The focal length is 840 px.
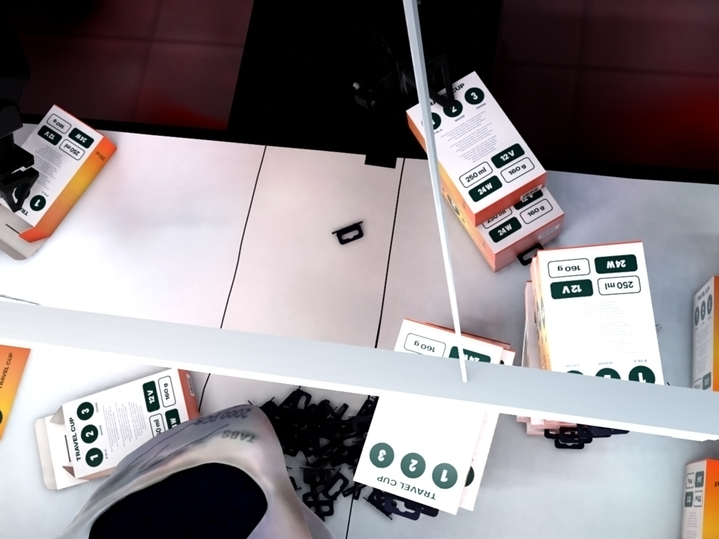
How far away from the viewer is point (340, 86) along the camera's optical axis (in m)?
1.977

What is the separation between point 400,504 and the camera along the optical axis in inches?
48.31

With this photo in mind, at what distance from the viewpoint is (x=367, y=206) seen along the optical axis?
1363 millimetres

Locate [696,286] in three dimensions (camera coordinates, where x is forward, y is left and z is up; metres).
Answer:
(1.253, -0.504, -0.025)

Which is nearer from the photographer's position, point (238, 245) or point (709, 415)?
point (709, 415)

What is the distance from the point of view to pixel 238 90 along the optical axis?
2.014 m

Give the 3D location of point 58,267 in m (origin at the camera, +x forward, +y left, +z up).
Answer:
(1.411, 0.506, 0.003)

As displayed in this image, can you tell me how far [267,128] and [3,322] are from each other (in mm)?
1402

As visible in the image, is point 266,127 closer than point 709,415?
No

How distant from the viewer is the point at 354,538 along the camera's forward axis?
1223 millimetres

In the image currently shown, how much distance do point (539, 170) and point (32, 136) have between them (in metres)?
0.851

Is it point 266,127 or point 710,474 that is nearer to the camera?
point 710,474

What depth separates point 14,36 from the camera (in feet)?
4.029

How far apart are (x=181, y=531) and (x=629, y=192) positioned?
0.825m

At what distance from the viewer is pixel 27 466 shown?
1.323 meters

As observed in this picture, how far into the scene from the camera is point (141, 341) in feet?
1.980

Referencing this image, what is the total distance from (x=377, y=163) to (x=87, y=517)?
697 millimetres
